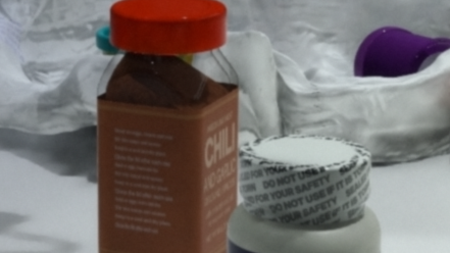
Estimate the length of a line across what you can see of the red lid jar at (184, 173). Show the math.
Physical size ≈ 5.5 cm
Edges: (96, 173), (237, 173)
Size in pixels = 237 - 96 = 141 px
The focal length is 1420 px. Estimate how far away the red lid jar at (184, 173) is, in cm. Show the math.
Distance from the camera = focal length × physical size / size in pixels = 1420 × 5.5 / 141 = 55.4 cm
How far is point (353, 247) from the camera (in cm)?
41.1
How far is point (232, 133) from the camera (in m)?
0.548
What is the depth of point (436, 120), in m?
0.722
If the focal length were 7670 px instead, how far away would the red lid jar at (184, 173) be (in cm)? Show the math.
Distance from the camera = focal length × physical size / size in pixels = 7670 × 5.5 / 141 = 299.2 cm
